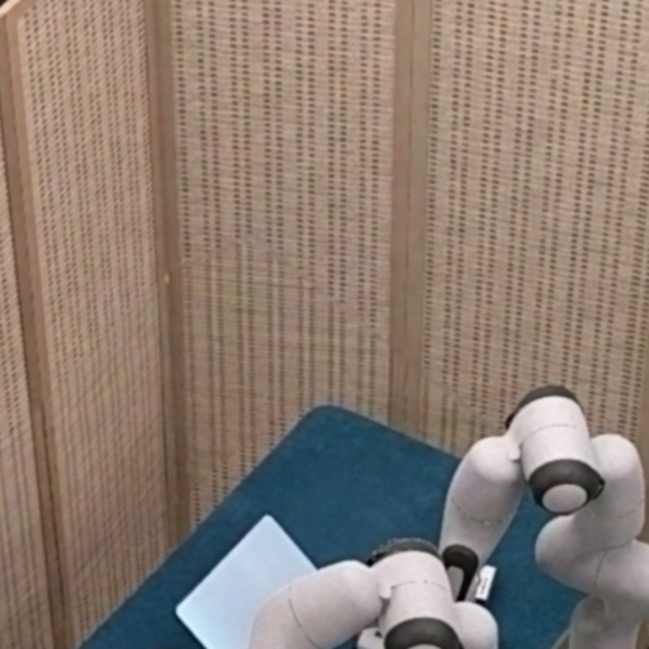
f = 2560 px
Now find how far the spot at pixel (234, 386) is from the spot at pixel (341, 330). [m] 0.29 metres
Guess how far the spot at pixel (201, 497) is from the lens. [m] 5.59 metres
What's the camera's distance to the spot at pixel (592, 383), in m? 5.12 metres
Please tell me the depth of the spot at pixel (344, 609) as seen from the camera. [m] 3.60 metres
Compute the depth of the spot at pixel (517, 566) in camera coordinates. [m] 4.70 metres
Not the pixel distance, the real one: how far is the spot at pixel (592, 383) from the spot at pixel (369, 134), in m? 0.69 metres
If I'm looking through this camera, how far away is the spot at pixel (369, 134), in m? 4.92 metres
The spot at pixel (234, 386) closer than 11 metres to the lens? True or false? True
